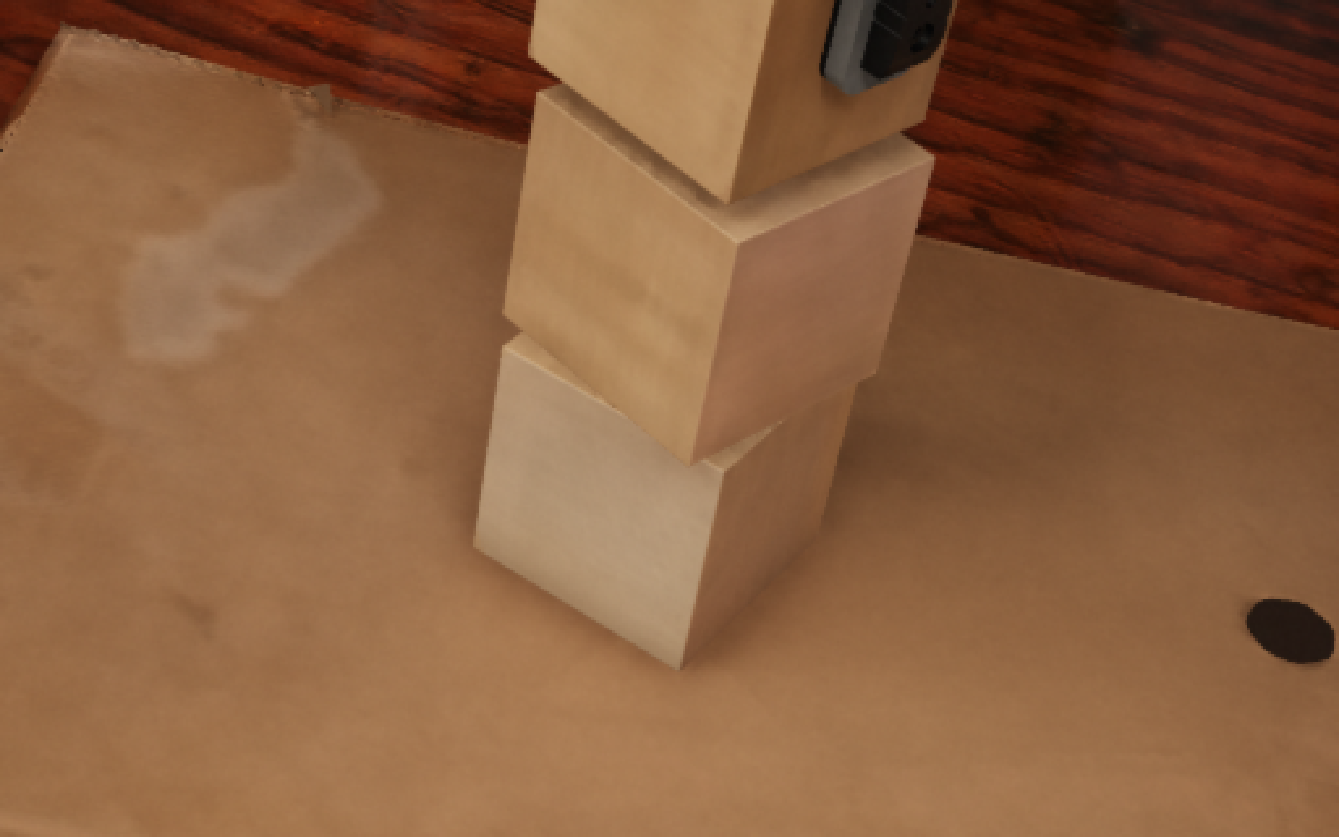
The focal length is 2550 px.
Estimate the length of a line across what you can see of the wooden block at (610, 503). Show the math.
True size ~ 8.3 cm
Opposite edges: (481, 484), (818, 534)
Apparent size = sqrt((818 - 481)**2 + (534 - 484)**2) = 341 px
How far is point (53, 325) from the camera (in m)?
0.626
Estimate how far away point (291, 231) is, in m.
0.671
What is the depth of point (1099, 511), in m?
0.639
